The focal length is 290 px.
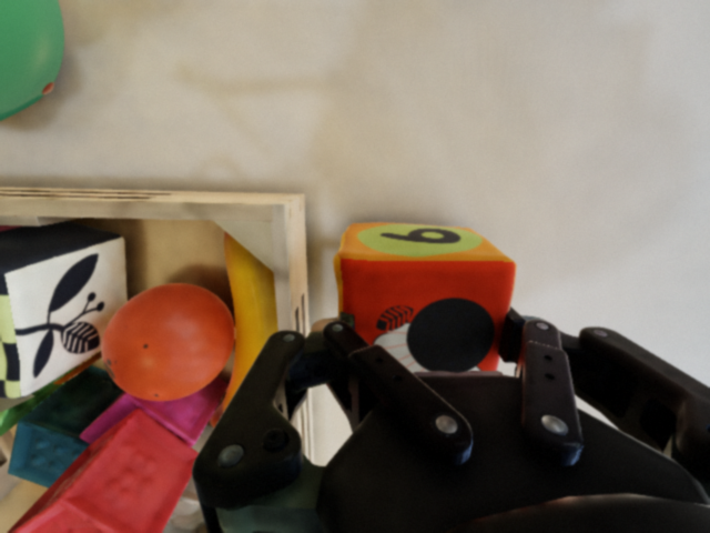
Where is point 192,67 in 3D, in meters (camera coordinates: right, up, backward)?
(-0.097, 0.118, -0.174)

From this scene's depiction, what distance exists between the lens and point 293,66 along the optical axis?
0.569ft

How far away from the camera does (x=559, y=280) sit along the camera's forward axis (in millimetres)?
217

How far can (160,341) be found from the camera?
15.7 centimetres

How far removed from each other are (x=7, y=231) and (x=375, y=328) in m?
0.201

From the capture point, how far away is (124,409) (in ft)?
0.619

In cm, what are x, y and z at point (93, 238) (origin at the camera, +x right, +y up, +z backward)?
(-15.7, 1.7, -17.6)

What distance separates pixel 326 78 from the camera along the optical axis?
0.575 feet

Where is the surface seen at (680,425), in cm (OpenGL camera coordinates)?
(8.6, -4.2, -7.7)

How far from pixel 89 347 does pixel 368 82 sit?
0.238 m

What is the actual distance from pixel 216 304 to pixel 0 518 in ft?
0.963

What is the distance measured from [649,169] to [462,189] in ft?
0.397

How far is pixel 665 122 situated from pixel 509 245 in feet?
0.375

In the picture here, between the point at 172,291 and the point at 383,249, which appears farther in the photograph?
the point at 172,291

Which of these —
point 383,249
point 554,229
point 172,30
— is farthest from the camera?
point 554,229

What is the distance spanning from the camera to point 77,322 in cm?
16.9

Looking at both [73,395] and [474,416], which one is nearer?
[474,416]

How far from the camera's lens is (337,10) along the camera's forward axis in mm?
164

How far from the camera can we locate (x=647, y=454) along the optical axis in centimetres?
6.8

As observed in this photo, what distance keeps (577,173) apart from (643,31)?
0.260 ft

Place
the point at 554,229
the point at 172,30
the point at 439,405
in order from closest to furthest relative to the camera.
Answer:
the point at 439,405 → the point at 172,30 → the point at 554,229

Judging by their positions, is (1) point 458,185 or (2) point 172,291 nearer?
(2) point 172,291

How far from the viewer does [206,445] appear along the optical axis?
0.069 meters
